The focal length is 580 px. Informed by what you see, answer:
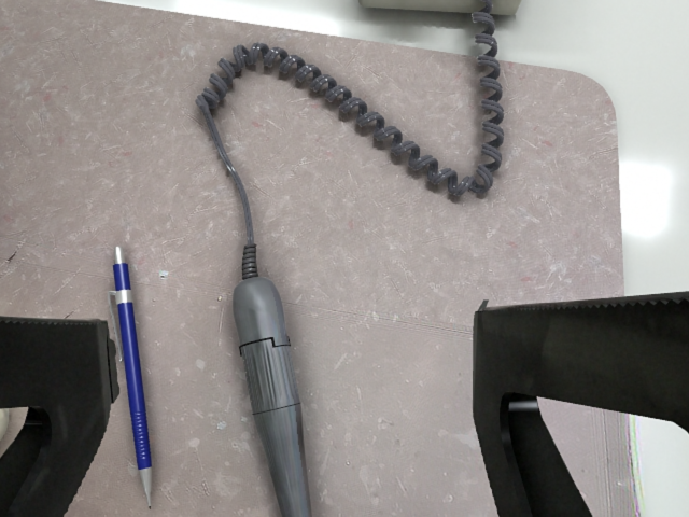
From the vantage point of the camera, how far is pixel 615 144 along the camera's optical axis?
385mm

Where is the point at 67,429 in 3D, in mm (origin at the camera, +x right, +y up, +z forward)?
(-35, -22, 75)

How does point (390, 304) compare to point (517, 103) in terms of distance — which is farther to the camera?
point (517, 103)

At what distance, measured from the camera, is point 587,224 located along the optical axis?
37.4cm

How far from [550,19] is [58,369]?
0.425m

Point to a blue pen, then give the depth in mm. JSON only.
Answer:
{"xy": [124, 279], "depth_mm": 369}

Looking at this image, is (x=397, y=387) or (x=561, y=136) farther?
(x=561, y=136)

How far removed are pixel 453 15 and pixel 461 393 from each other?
0.264m

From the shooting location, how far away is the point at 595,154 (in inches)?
15.12

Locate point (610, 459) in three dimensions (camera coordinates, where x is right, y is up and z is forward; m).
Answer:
(0.161, -0.121, 0.343)

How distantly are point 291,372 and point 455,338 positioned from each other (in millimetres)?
105

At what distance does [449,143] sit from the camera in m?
0.389

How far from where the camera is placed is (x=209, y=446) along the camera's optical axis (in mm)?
354

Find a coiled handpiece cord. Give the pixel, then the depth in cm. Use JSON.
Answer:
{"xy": [215, 80], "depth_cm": 38.6}

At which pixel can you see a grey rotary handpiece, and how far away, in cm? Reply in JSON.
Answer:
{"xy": [277, 382], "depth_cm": 33.3}

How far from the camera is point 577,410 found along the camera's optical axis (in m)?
0.350

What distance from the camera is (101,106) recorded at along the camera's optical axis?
0.404 meters

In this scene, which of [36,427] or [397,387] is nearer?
[36,427]

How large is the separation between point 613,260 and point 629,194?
0.048m

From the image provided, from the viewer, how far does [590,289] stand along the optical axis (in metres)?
0.365
